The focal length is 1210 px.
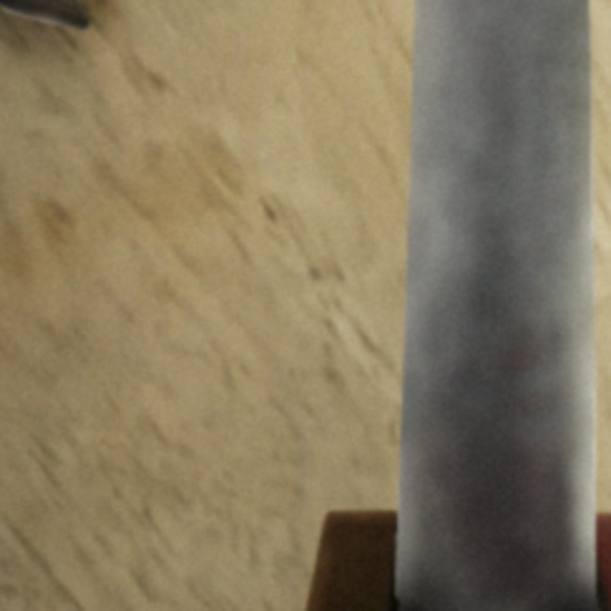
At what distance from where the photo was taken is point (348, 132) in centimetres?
17.0

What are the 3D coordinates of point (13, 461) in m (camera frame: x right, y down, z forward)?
(-0.043, 0.023, 0.190)

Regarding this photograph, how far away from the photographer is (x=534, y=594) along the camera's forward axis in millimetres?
88

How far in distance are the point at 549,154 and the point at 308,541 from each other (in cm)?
11.5

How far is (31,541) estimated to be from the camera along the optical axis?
193 millimetres

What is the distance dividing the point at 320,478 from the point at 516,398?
0.335 feet

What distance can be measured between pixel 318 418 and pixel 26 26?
0.229 ft

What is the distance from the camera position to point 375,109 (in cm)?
16.8

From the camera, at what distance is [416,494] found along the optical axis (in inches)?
3.47

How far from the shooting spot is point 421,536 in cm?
8.8

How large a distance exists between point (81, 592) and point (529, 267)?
129 millimetres

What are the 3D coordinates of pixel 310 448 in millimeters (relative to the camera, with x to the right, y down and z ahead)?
(1, 21, 184)

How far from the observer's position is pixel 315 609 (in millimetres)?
89

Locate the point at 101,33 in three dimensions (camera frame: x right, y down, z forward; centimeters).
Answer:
(-2.8, -3.8, 16.9)

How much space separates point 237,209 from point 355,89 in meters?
0.024

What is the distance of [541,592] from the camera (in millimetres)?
88

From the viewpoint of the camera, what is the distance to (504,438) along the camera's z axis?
0.086m
